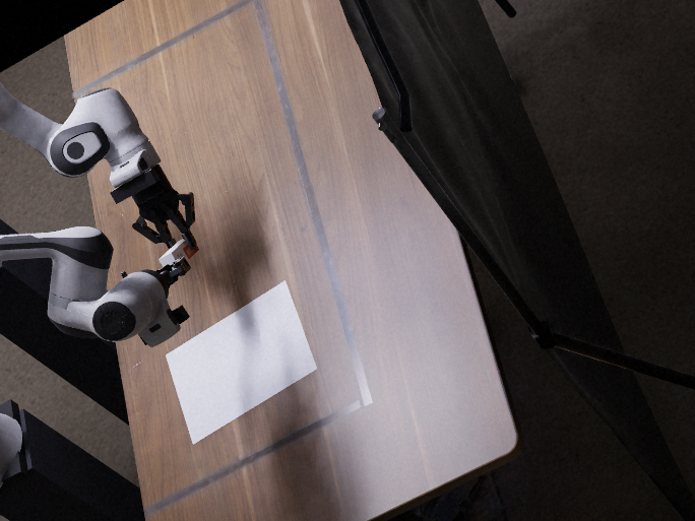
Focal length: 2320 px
Not the length, the width: how wide is the white paper?
A) 0.58 m
B) 0.28 m
B
What is the distance between the camera and the white paper?
A) 4.36 m
B) 7.40 m
A
